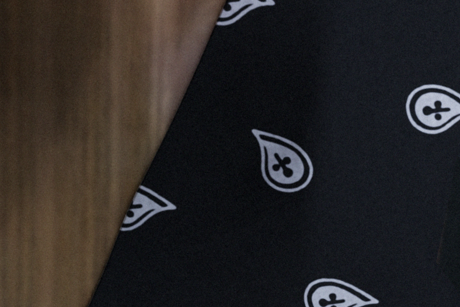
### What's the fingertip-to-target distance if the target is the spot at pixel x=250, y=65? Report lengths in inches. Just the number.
2.9

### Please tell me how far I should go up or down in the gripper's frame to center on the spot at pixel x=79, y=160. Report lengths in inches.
0.6 down

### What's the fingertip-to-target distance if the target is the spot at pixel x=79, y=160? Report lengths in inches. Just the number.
3.1

